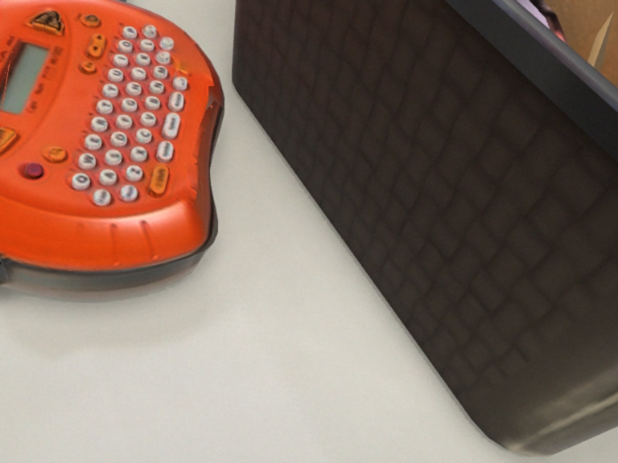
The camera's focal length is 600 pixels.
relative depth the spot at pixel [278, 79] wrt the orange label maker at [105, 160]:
54 mm
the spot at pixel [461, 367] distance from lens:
247 mm
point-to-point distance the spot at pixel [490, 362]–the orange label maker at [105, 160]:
171 mm
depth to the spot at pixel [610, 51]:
200 mm
